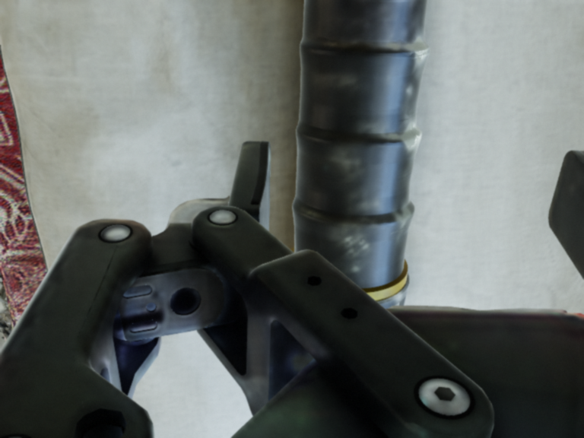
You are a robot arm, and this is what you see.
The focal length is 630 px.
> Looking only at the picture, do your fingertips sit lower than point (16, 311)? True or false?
False.
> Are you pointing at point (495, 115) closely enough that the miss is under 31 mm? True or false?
False
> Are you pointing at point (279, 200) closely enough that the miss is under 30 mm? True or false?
False
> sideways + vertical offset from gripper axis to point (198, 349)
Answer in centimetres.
Move 7.2 cm to the left and 11.8 cm down.
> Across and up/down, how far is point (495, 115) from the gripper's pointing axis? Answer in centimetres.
In the gripper frame, pointing the fingers straight at point (495, 115) calls for a shift of 5.0 cm to the right and 1.9 cm down.
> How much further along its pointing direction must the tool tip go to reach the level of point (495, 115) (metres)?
Close to 0.083 m.
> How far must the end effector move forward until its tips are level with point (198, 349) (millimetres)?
56 mm in the pointing direction.
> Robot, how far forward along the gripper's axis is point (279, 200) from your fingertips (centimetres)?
About 7.6 cm along the axis.
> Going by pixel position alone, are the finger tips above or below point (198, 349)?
The finger tips appear above point (198, 349) in the image.
